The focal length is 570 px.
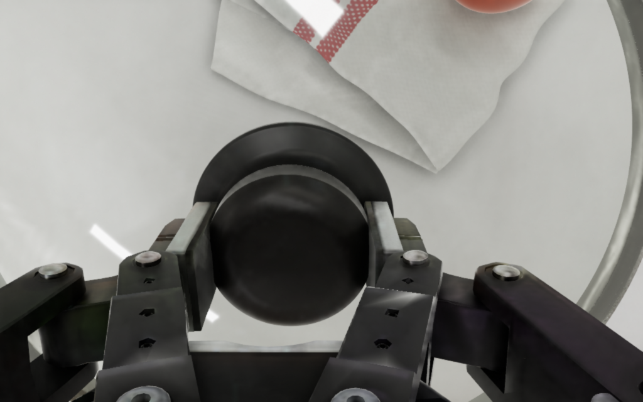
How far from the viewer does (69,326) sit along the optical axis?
115 millimetres

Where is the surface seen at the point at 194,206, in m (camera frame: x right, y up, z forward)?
(-0.035, -0.001, 0.158)

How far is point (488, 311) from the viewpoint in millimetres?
114

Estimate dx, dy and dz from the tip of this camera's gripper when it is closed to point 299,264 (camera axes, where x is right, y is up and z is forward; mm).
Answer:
(3, -7, -25)

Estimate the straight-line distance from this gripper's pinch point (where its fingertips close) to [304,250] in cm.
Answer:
2.7

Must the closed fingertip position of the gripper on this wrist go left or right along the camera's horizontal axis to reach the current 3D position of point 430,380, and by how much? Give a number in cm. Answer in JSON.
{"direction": "right", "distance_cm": 3.1}

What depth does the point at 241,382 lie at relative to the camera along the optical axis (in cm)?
8.8

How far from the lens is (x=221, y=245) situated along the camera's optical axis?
14.5 centimetres

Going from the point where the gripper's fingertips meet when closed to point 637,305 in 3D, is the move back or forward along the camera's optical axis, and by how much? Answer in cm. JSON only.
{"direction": "forward", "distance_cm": 19.3}

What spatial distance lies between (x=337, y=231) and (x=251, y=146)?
0.123 ft

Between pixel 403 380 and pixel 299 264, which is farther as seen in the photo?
pixel 299 264

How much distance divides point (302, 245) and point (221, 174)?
36mm

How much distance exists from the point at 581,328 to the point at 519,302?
12 millimetres

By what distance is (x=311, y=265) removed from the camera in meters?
0.146

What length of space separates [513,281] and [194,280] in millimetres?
71

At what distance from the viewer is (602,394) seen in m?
0.083

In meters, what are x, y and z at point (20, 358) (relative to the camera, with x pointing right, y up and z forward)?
(-0.055, -0.029, 0.104)

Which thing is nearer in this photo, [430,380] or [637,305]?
[430,380]

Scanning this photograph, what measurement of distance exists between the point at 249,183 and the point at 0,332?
0.212 feet

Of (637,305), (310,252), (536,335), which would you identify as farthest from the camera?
(637,305)

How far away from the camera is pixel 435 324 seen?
119 millimetres

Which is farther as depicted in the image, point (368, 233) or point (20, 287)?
point (368, 233)

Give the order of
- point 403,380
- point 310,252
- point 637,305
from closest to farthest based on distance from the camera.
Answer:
point 403,380, point 310,252, point 637,305

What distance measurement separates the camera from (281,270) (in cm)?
14.6

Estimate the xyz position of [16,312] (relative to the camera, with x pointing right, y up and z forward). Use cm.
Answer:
(-5.6, -2.0, 10.3)

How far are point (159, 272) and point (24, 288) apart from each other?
26mm

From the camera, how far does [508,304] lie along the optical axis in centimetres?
10.6
